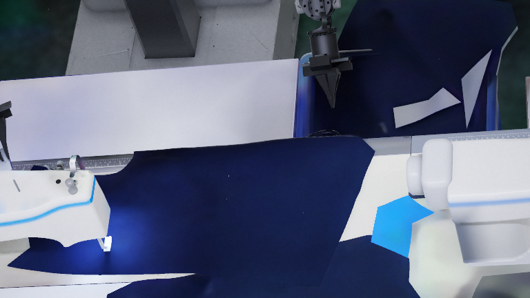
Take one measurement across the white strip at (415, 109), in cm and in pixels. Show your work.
Physical span ≈ 13.3 cm
Endpoints: (394, 118), (452, 95)
Span in pixels = sqrt((452 - 394)^2 + (118 - 95)^2) = 62 px
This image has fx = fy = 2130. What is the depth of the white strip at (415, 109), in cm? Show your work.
Depth = focal length * physical span / span in pixels = 2130 * 13.3 / 62 = 456.9 cm
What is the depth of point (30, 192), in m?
3.970
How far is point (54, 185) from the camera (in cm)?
396.7
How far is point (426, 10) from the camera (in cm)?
466.4
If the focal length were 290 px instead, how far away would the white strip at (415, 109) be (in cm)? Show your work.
Depth = focal length * physical span / span in pixels = 290 * 13.3 / 62 = 62.2 cm
